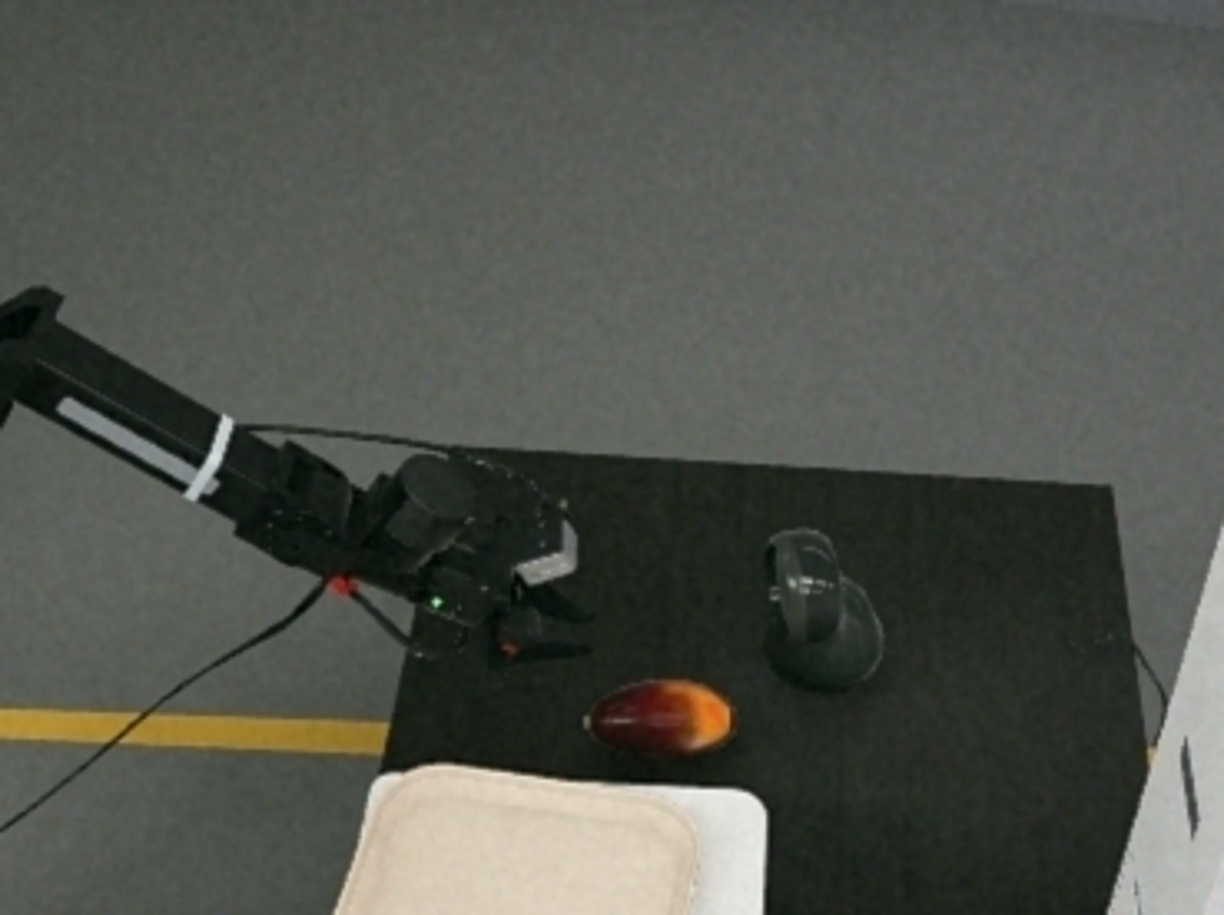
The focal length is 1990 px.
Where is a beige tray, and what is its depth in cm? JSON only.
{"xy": [459, 876], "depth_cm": 146.2}
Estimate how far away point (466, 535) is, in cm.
186.7
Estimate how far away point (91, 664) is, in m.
2.942
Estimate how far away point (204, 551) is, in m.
3.119
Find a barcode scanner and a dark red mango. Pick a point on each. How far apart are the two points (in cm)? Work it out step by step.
Barcode scanner: pixel (840, 641), depth ≈ 170.3 cm
Dark red mango: pixel (635, 711), depth ≈ 164.9 cm
Gap across the image ≈ 18.1 cm
Depth gap = 170.3 - 164.9 = 5.4 cm
Distance = √(gap across the image² + depth gap²) = √(18.1² + 5.4²) = 18.9 cm
